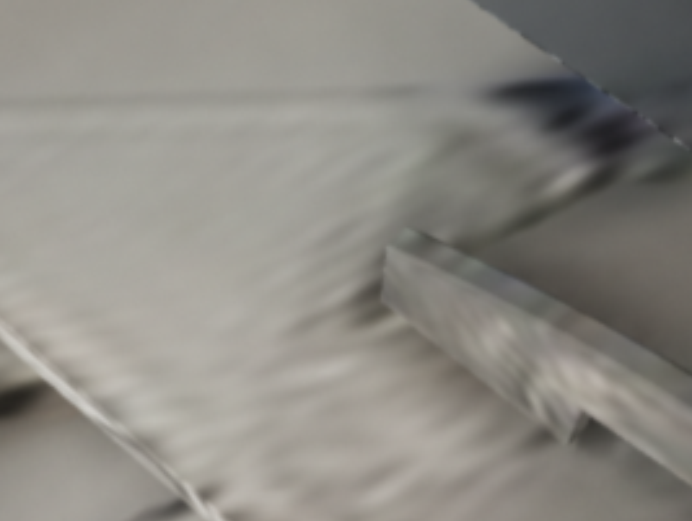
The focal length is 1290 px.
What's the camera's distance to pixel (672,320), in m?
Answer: approx. 0.169 m
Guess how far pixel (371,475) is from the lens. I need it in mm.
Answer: approx. 156 mm
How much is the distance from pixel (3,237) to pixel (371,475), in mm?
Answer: approx. 58 mm
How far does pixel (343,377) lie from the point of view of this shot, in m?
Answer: approx. 0.163 m
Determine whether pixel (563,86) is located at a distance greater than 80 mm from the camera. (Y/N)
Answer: Y
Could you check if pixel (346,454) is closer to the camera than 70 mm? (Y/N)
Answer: N
